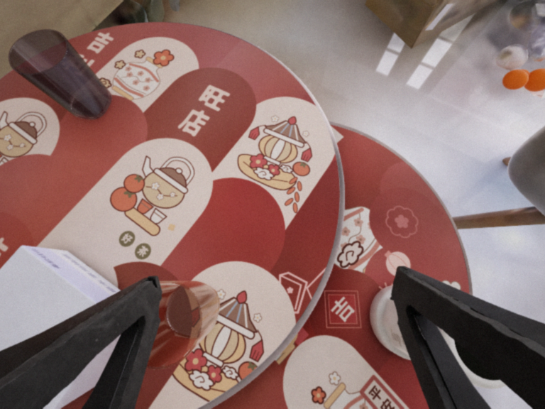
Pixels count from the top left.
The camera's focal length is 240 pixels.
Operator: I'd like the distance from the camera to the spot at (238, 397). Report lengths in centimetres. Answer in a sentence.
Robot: The spot at (238, 397) lies at roughly 30.6cm from the camera.
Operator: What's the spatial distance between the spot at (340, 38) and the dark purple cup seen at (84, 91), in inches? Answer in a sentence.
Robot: The estimated distance from the dark purple cup seen at (84, 91) to the spot at (340, 38) is 37.4in.
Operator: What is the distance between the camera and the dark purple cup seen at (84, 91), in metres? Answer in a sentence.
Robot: The distance from the camera to the dark purple cup seen at (84, 91) is 0.316m.
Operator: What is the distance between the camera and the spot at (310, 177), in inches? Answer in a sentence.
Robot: The distance between the lens and the spot at (310, 177) is 13.3in.
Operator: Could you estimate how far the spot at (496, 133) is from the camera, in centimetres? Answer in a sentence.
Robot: In this image, the depth of the spot at (496, 133) is roughly 81.5cm.
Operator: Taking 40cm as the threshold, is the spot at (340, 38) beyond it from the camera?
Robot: yes
